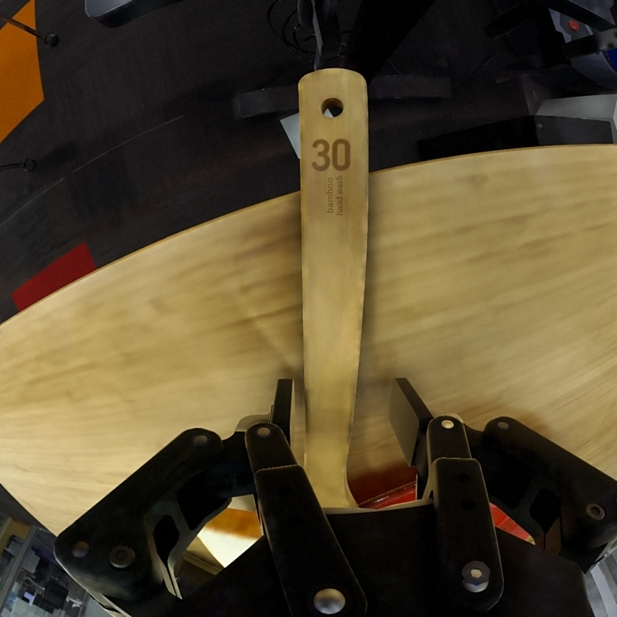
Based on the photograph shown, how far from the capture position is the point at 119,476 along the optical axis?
173 millimetres

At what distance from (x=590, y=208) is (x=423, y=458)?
14.8cm

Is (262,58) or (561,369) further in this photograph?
(262,58)

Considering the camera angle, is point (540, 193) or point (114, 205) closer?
point (540, 193)

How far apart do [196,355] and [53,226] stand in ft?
3.847

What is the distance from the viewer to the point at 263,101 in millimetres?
665

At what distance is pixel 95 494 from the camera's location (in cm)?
18.9

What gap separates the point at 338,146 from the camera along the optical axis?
0.301 ft

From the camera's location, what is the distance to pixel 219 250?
11.5 centimetres

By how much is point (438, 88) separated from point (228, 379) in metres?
0.907

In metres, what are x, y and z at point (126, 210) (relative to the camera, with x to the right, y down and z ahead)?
(-0.582, -0.314, 0.836)

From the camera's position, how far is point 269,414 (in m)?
0.104

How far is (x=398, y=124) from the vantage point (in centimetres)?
76.0

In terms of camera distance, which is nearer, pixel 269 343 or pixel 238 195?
pixel 269 343

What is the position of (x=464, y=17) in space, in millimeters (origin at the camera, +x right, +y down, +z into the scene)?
(506, -946, 586)

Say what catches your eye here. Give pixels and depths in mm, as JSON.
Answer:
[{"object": "wooden spatula", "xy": [329, 426], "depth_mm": 119}]

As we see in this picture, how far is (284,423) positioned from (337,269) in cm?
5.4

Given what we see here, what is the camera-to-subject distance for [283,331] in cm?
12.8
